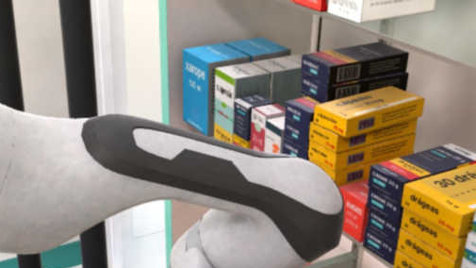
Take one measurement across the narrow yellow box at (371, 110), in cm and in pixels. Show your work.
Physical size ≈ 13.6 cm
Endpoints: (316, 125), (423, 97)
Size in pixels = √((423 − 316)² + (125 − 97)²) = 111 px
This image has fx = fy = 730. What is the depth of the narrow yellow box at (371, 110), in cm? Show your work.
Distance = focal length × physical size ÷ size in pixels = 730 × 13.6 ÷ 111 = 89.4 cm
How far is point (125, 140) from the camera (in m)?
0.55
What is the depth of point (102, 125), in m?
0.55
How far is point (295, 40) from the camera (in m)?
1.26
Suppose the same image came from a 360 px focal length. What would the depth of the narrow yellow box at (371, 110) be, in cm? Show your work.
Distance = focal length × physical size ÷ size in pixels = 360 × 13.6 ÷ 111 = 44.1 cm
